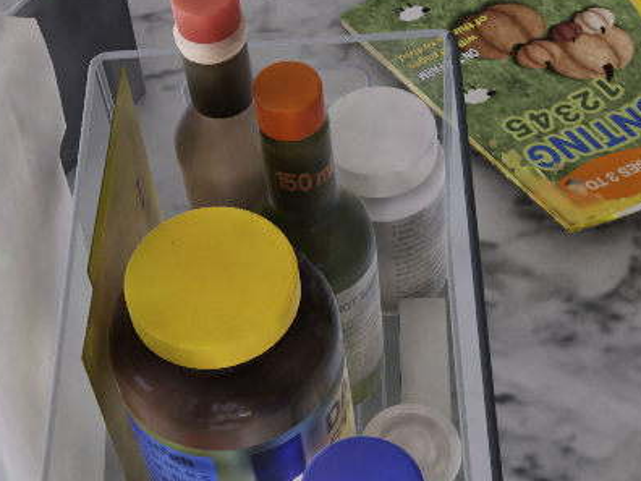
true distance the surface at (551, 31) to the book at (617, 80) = 4.5 cm
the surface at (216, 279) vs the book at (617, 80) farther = the book at (617, 80)
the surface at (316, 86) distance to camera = 49.2 cm
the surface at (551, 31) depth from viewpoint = 73.8 cm
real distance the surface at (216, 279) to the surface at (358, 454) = 7.1 cm
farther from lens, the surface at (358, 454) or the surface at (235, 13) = the surface at (235, 13)
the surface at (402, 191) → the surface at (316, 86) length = 10.2 cm
